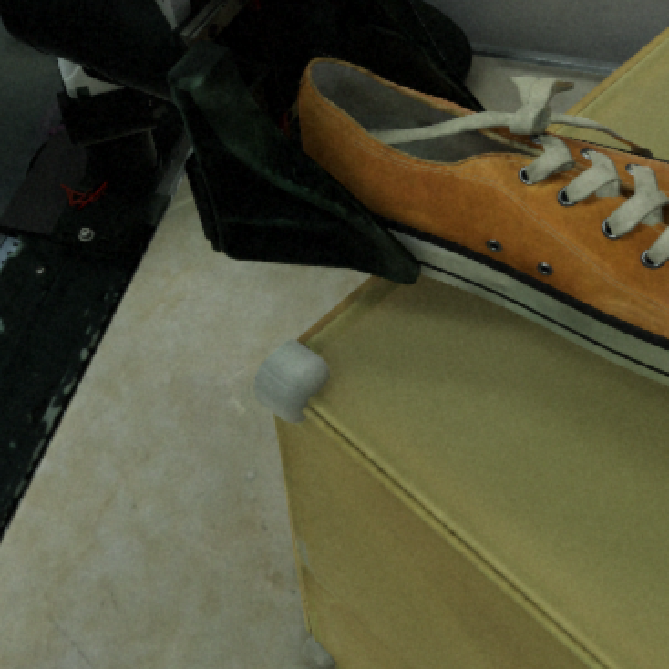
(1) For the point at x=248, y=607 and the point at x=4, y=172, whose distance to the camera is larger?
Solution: the point at x=4, y=172
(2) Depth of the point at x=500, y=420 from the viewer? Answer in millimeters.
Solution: 430 millimeters
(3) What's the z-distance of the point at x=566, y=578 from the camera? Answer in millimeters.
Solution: 393 millimeters
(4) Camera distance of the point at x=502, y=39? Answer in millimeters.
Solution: 1140 millimeters
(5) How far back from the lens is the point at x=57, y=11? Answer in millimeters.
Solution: 416 millimeters
